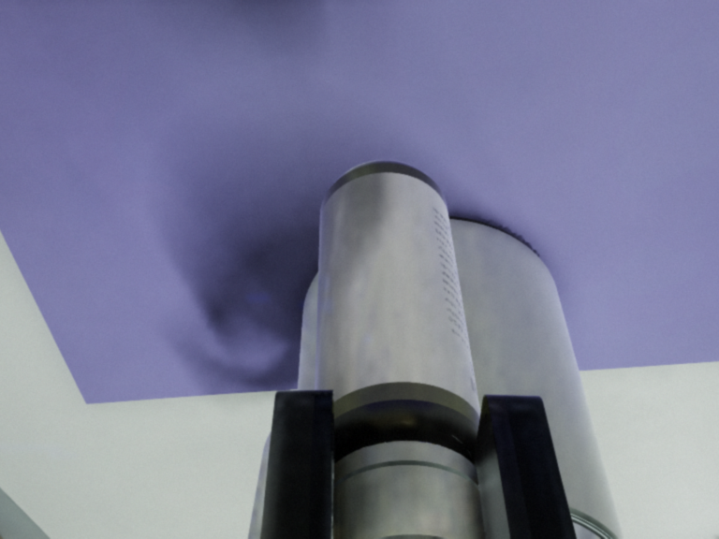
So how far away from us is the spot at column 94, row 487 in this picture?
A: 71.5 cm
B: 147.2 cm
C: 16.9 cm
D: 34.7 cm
D

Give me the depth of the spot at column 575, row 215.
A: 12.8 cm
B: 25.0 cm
B

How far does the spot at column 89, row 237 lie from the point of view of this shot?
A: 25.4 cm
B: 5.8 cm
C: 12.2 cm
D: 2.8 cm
A

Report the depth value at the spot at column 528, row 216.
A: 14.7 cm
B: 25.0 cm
B

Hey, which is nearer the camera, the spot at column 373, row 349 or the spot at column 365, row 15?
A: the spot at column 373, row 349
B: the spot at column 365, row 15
A

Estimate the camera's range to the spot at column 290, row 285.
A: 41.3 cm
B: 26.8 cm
B

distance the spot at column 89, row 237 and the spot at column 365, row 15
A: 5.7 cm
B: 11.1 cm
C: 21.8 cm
B

